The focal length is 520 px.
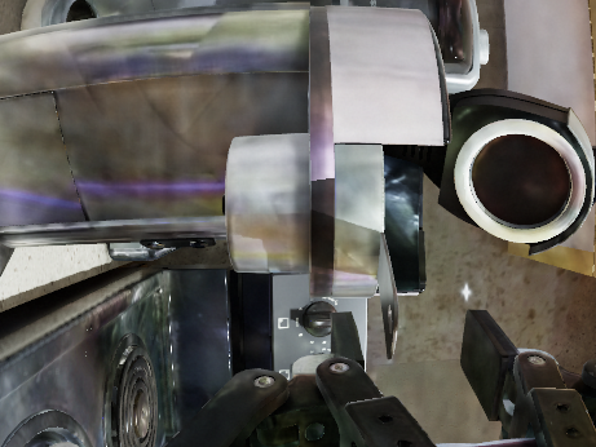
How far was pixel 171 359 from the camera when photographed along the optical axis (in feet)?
2.29

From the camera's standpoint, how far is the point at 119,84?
0.916 ft

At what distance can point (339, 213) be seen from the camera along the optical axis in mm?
215

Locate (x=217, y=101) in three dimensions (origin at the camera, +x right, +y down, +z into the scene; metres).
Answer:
(-0.045, -0.069, 0.286)

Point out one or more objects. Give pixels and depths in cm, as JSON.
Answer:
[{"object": "espresso machine", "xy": [63, 114], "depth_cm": 28.8}]

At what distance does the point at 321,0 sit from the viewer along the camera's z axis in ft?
1.56

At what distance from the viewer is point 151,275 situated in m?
0.64

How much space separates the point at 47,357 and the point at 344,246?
0.814 feet

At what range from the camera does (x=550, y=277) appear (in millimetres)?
815

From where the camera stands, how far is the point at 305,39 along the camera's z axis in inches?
10.63

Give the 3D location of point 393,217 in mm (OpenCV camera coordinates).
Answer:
(58, -4, 311)

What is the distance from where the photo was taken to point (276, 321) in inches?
26.76
